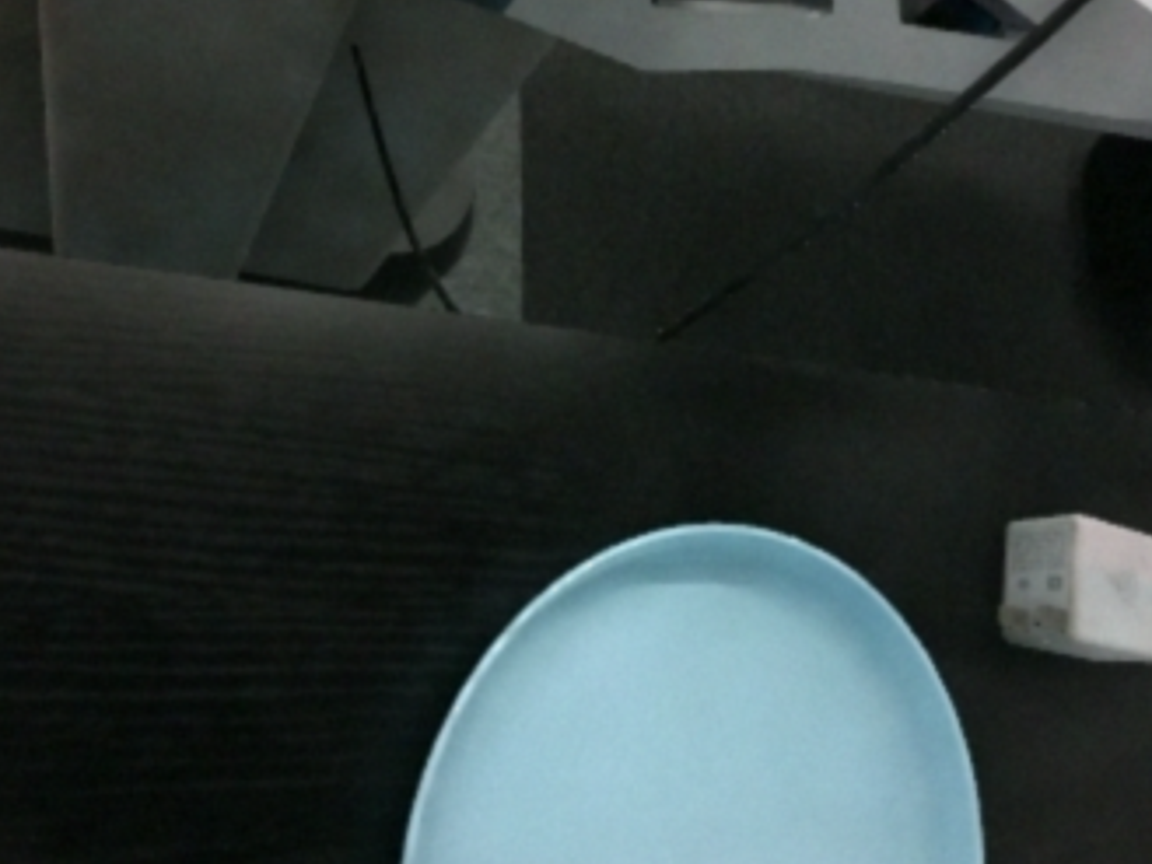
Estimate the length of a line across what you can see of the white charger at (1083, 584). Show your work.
Actual span ≈ 4.7 cm
Endpoints: (1083, 517), (1083, 656)
Apparent span = 656 − 517 = 139 px
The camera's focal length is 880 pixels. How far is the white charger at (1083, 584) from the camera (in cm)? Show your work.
Depth = focal length × actual span ÷ apparent span = 880 × 4.7 ÷ 139 = 29.8 cm
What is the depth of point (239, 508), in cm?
20.5
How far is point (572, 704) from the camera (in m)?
0.231
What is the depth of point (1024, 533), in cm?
30.7
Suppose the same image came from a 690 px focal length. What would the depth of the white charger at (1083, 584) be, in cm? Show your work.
Depth = focal length × actual span ÷ apparent span = 690 × 4.7 ÷ 139 = 23.3 cm
